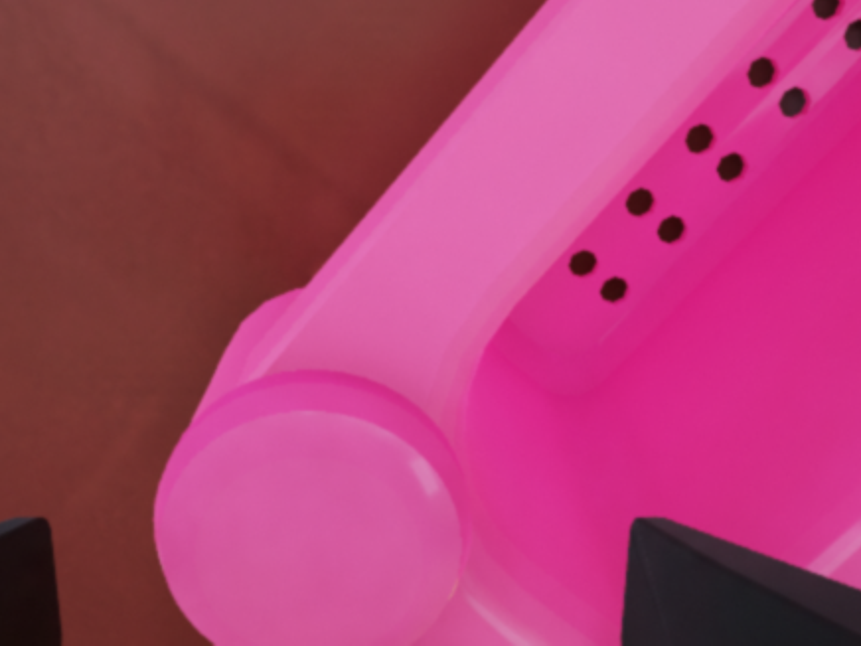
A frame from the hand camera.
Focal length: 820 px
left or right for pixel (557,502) Right
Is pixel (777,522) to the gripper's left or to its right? Right
